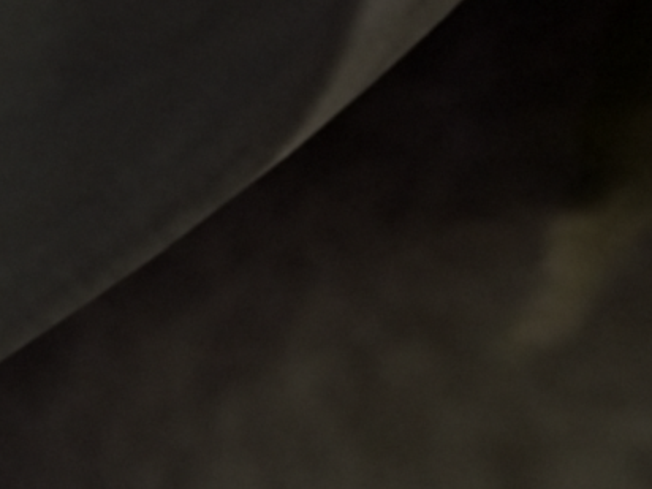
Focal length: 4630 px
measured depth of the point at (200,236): 0.516m
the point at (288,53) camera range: 0.441m
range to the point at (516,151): 0.522m
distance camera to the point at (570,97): 0.528m
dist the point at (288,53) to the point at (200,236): 0.077m
